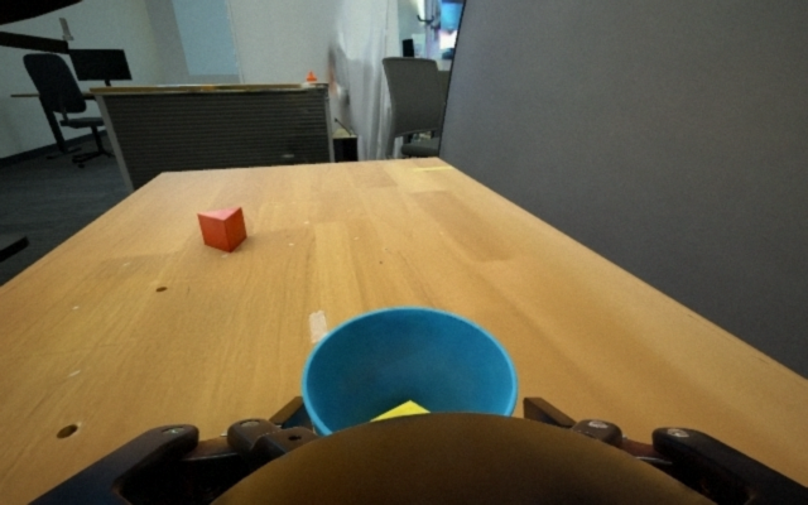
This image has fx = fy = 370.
- approach-axis distance from the fingertips to the red block at (216,225): 235 mm
- pre-approach TCP alignment for the red block at (216,225): left: 214 mm, then up: 132 mm
- the spot at (481,273) offset above or below gripper aim (wrist camera): up: 76 mm
- remaining stroke from the jaw tips to the spot at (0,471): 33 mm
- the spot at (213,230) forward offset from the jaw tips along the approach axis: 242 mm
- fingertip plane to the spot at (481,273): 205 mm
- Cam view up-or-down from the tool axis for the spot at (213,230): up
- side offset from the jaws to the spot at (481,273): right: 73 mm
